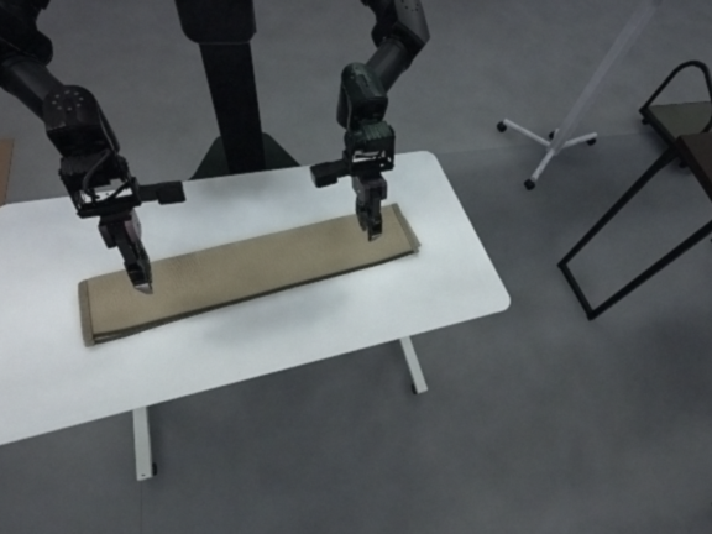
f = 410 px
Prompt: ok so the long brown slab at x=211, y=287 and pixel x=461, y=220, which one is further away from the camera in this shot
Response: pixel x=461, y=220

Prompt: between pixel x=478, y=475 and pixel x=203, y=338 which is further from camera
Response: pixel x=478, y=475

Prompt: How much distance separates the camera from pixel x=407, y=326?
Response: ~995 millimetres

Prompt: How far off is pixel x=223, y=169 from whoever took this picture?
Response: ~1820 millimetres

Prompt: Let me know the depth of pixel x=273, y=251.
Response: ~1067 millimetres

